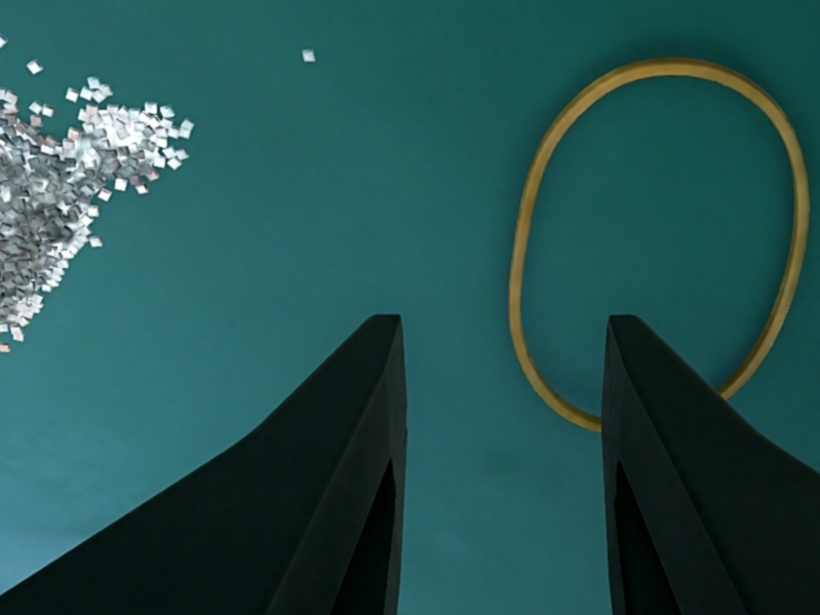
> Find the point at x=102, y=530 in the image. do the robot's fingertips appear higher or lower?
Higher.
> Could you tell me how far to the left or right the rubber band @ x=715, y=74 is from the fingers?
Right by 0.9 in.
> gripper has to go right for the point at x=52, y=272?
No.
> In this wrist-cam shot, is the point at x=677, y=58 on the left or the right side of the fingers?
Right.
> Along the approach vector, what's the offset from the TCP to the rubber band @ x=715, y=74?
~0.8 in.
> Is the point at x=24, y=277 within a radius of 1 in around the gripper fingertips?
No.
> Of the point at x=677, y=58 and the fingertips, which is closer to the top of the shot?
The point at x=677, y=58.
